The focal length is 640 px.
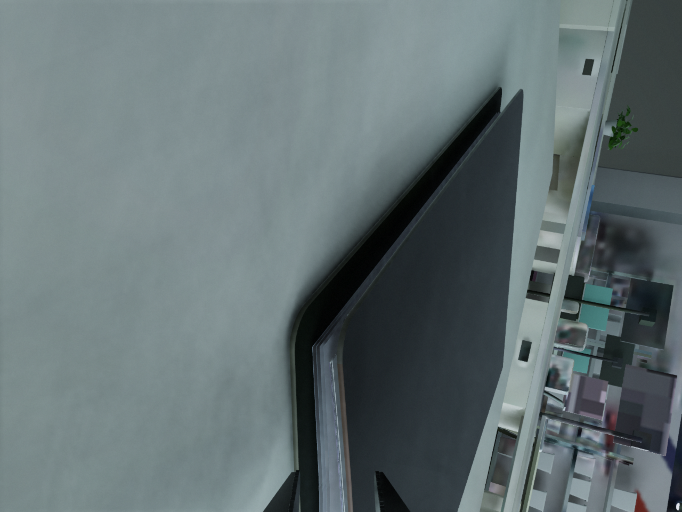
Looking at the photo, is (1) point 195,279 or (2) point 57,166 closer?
(2) point 57,166

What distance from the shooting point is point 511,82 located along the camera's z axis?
496mm

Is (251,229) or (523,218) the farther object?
(523,218)

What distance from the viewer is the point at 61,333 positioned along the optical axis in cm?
10.1

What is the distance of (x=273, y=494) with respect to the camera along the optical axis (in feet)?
0.64

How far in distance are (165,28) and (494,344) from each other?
0.40m

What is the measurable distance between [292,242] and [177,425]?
59mm

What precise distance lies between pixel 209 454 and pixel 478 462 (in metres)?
0.72

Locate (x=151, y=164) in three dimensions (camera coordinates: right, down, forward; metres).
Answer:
(-0.034, -0.016, 0.114)

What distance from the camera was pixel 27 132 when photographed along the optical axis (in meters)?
0.09

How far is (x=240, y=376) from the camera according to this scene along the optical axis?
0.525 ft

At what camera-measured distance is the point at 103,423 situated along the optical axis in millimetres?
114

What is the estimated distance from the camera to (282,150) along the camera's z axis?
160 mm

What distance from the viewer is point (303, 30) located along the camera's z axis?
0.521 feet

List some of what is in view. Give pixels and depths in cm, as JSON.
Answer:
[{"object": "black rectangular slab", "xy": [387, 396], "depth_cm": 22.1}]

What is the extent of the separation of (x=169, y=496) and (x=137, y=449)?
0.067 feet

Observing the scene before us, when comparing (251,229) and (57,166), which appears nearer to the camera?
(57,166)

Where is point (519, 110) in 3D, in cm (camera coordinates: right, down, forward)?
(12.0, -9.8, 43.1)
